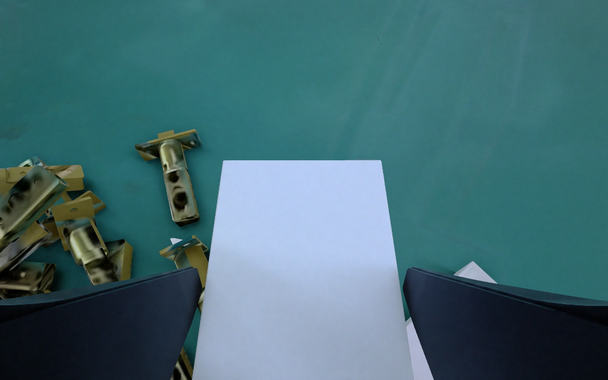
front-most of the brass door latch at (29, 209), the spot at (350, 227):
spot at (350, 227)
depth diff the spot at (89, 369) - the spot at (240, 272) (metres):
-0.059
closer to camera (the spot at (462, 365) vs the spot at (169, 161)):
spot at (462, 365)
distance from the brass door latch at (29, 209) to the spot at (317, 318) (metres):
0.214
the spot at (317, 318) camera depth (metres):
0.112
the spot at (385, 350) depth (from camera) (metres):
0.107
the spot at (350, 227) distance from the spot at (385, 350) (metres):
0.044
